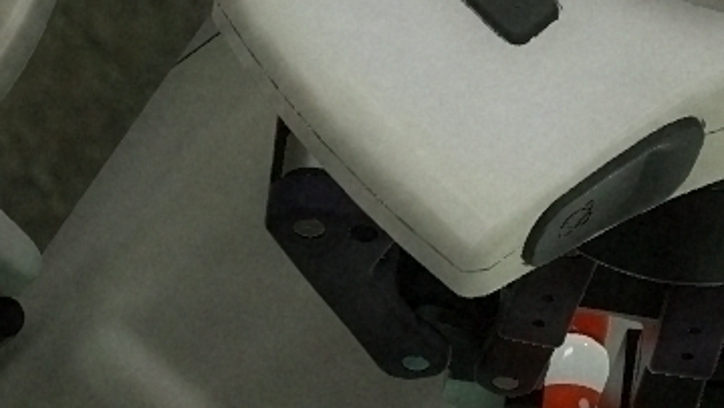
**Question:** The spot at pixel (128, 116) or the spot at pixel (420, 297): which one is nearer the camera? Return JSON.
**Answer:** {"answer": "spot at pixel (420, 297)"}

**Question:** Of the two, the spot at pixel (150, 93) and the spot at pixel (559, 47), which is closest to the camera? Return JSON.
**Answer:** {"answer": "spot at pixel (559, 47)"}

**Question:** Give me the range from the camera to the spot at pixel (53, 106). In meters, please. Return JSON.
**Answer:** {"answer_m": 2.08}

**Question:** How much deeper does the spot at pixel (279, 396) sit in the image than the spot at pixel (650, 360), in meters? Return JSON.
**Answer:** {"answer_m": 0.74}

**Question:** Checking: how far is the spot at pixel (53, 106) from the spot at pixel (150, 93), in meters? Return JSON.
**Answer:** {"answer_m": 0.06}

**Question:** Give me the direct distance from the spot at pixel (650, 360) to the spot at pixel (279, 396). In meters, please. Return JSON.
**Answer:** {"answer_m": 0.75}

